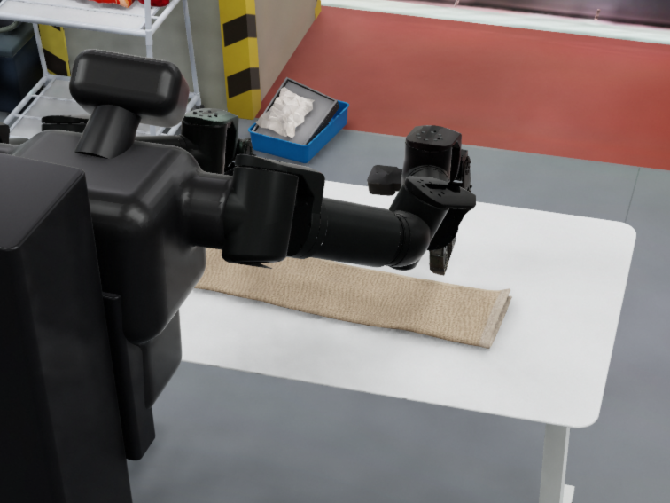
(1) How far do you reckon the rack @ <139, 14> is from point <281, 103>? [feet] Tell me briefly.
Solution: About 1.7 ft, straight-line.
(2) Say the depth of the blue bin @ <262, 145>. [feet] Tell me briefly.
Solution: The camera is 15.1 ft from the blue bin @ <262, 145>.
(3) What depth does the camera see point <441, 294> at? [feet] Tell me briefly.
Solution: I'd estimate 8.8 ft.
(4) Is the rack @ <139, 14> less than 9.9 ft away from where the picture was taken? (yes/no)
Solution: No
